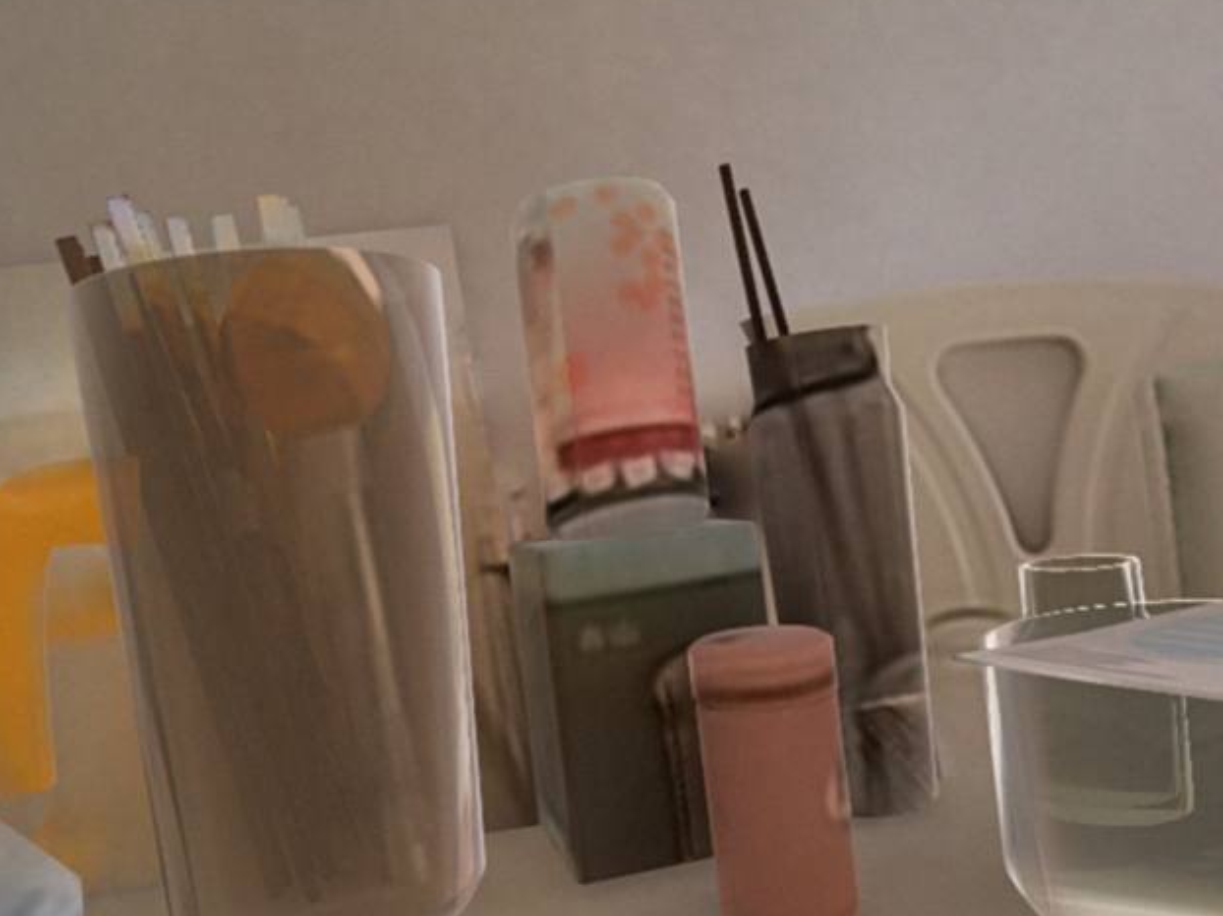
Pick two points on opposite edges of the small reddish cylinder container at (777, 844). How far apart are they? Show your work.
Real span ≈ 4.1 cm
Opposite edges: (710, 824), (849, 807)
Apparent span = sqrt((849 - 710)^2 + (824 - 807)^2) = 140 px
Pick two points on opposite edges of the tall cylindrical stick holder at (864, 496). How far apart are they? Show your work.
Real span ≈ 18.2 cm
Opposite edges: (814, 330), (875, 817)
Apparent span = sqrt((875 - 814)^2 + (817 - 330)^2) = 491 px
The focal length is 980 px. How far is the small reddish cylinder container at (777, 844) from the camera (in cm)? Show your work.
Distance from the camera = focal length * real span / apparent span = 980 * 4.1 / 140 = 28.7 cm
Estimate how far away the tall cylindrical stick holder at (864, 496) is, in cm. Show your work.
Distance from the camera = focal length * real span / apparent span = 980 * 18.2 / 491 = 36.3 cm
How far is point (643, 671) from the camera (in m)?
0.34
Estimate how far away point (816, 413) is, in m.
0.36
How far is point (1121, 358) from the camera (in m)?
0.48
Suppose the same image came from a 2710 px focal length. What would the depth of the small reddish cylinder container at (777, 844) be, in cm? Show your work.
Distance from the camera = focal length * real span / apparent span = 2710 * 4.1 / 140 = 79.4 cm
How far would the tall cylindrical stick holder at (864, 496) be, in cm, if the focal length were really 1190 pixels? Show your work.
Distance from the camera = focal length * real span / apparent span = 1190 * 18.2 / 491 = 44.1 cm
